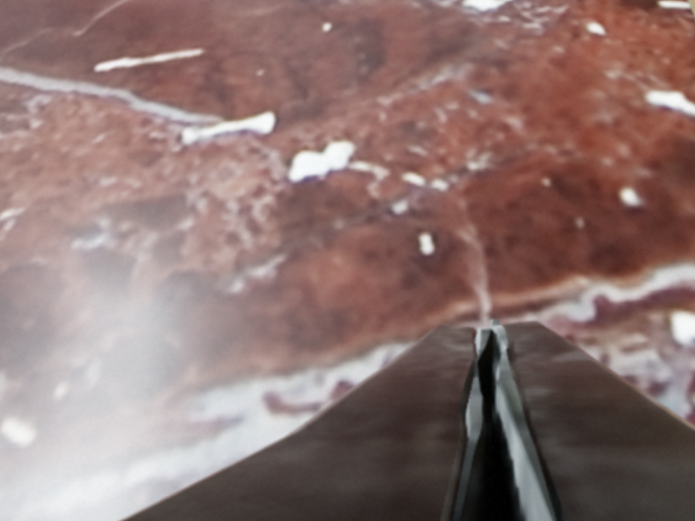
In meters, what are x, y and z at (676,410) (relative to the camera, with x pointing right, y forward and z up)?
(0.034, 0.084, -0.016)

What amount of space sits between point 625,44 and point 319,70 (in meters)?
0.046

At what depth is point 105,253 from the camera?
109 mm

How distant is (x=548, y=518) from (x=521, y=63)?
101 mm

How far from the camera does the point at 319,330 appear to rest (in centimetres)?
9.7

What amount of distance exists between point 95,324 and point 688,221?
7.1 cm

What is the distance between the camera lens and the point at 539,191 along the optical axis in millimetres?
105

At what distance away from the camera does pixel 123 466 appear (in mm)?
91

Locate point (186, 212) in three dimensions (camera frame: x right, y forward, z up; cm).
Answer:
(-2.0, 11.1, 0.6)

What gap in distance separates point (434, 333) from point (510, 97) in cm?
5.9

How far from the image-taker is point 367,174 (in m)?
0.111

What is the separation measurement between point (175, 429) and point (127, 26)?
72 millimetres

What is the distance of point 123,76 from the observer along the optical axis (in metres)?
0.130

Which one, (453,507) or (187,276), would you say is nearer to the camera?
(453,507)

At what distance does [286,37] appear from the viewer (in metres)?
0.131

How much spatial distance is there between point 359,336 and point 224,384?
0.60 inches

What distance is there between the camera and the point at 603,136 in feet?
0.359

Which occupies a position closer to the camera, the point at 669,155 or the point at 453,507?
the point at 453,507

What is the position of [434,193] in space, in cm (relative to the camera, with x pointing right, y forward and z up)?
(1.1, 10.7, 0.9)

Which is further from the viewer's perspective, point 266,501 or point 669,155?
point 669,155

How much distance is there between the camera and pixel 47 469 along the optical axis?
9.2cm
